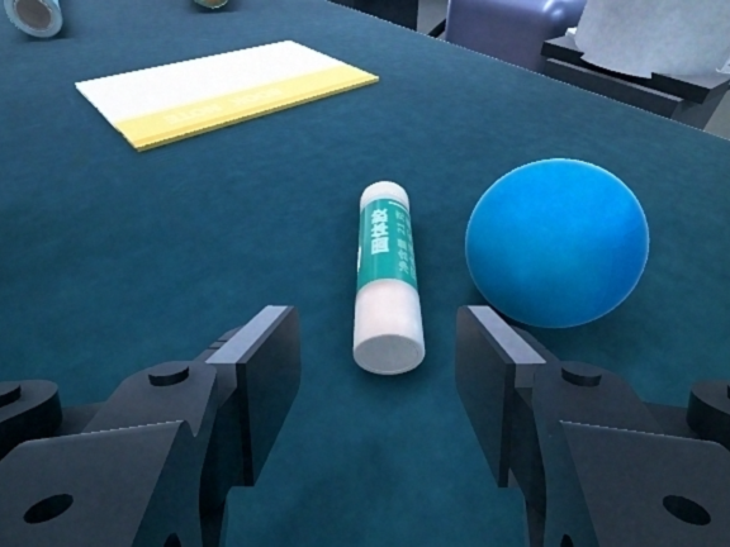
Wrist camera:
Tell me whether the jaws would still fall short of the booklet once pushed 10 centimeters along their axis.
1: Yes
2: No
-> 1
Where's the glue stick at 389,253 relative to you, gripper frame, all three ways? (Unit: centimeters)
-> Right 0.4 centimeters, up 1.4 centimeters, forward 6.8 centimeters
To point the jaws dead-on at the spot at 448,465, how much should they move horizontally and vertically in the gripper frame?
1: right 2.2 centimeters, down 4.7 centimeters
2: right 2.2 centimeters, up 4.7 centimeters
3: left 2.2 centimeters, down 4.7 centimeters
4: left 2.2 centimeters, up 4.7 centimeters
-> 1
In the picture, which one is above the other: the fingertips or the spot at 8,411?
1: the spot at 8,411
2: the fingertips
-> 2
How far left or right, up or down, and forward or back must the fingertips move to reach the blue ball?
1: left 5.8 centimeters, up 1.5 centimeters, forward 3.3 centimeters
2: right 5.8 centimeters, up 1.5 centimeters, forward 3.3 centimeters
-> 2
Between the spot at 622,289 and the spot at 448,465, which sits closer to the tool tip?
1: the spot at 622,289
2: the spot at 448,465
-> 2
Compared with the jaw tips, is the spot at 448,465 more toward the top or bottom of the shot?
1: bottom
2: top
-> 1
